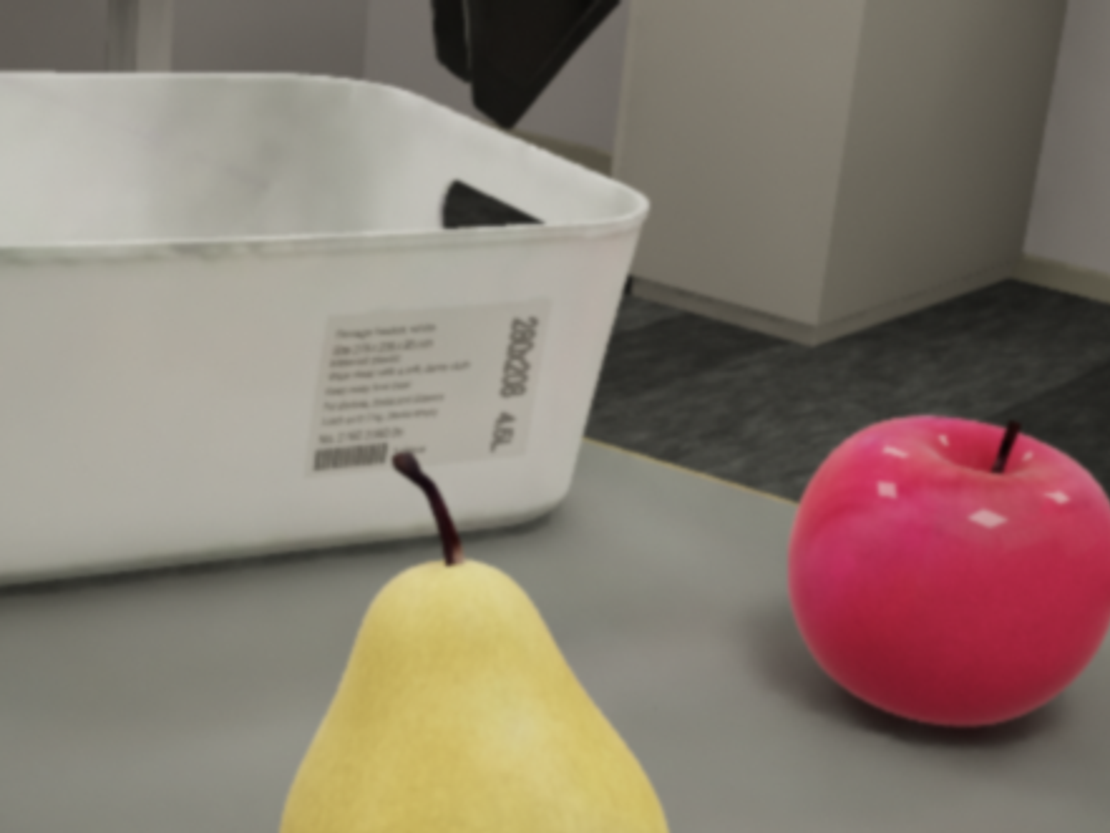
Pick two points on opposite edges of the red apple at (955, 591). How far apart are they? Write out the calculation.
Physical size ≈ 7.9 cm
Opposite edges: (955, 417), (955, 724)
Apparent size = 724 - 417 = 307 px
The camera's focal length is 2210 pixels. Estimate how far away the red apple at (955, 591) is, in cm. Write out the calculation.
Distance from the camera = focal length · physical size / apparent size = 2210 · 7.9 / 307 = 56.9 cm
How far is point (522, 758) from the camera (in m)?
0.380
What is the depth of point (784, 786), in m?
0.513
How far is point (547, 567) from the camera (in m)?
0.624
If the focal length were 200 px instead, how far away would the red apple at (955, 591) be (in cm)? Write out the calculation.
Distance from the camera = focal length · physical size / apparent size = 200 · 7.9 / 307 = 5.1 cm
